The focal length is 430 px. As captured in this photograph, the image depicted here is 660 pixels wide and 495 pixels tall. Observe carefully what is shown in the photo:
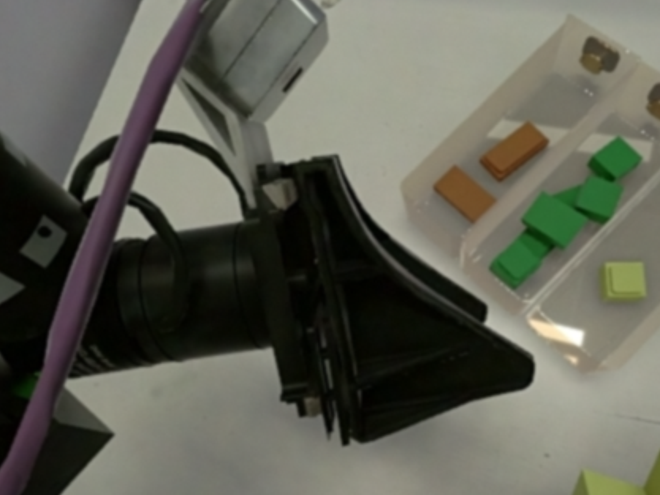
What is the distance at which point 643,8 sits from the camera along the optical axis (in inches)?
18.21

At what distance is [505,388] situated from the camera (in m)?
0.162

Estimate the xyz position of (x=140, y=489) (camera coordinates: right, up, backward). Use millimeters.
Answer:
(-190, -253, -440)

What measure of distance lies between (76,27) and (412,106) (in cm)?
45.2

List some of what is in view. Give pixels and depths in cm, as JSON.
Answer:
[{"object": "small yellow green toy brick", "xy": [618, 287], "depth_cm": 34.9}, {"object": "brown toy brick", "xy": [451, 184], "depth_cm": 43.8}]

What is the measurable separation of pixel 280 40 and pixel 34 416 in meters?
0.123

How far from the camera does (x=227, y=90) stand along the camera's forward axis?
15.2 cm

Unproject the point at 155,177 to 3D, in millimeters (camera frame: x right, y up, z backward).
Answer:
(-203, 75, -569)

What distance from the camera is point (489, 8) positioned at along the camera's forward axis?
0.517 meters

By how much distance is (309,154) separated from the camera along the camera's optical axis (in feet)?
1.703

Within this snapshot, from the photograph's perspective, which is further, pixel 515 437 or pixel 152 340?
pixel 515 437

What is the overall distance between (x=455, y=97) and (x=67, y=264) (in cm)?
44.3

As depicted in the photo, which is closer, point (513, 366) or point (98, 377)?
point (513, 366)

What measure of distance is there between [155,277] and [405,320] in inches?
3.83

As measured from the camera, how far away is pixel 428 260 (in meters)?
0.435

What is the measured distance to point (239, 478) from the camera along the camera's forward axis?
414 mm

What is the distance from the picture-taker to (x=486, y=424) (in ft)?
1.198

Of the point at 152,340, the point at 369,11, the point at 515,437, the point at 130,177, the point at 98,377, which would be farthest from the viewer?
the point at 369,11
